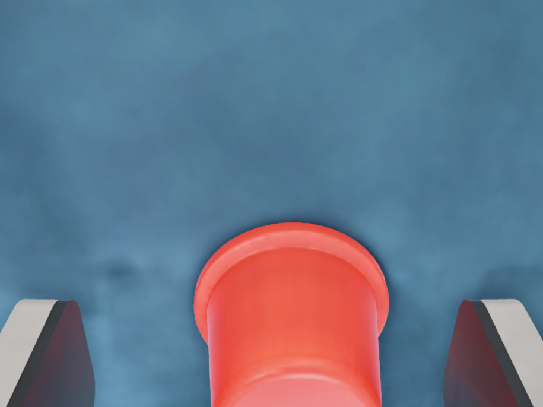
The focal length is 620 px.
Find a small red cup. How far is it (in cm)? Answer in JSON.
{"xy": [319, 384], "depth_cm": 7.7}
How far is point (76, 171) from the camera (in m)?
0.089
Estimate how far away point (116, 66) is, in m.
0.081
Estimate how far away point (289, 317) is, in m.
0.082
